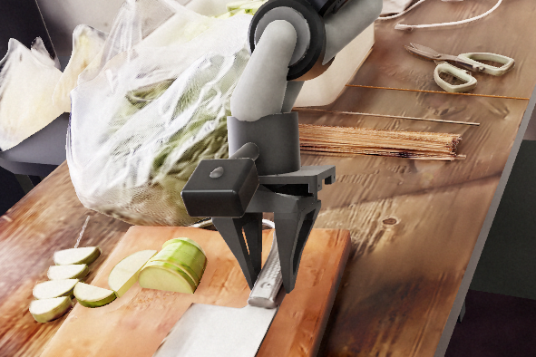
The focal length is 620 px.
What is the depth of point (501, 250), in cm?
141.3
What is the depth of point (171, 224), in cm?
69.7
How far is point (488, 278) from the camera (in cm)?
148.5
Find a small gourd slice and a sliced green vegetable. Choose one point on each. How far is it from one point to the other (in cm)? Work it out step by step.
Small gourd slice: at (82, 294), depth ≈ 62.2 cm
Sliced green vegetable: at (174, 280), depth ≈ 59.2 cm
Difference in the image plane ≈ 9.6 cm
Depth difference = 62.2 - 59.2 = 3.0 cm
Straight-line distance = √(difference in the image plane² + depth difference²) = √(9.6² + 3.0²) = 10.1 cm
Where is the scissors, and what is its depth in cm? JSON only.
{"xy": [474, 66], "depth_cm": 82.8}
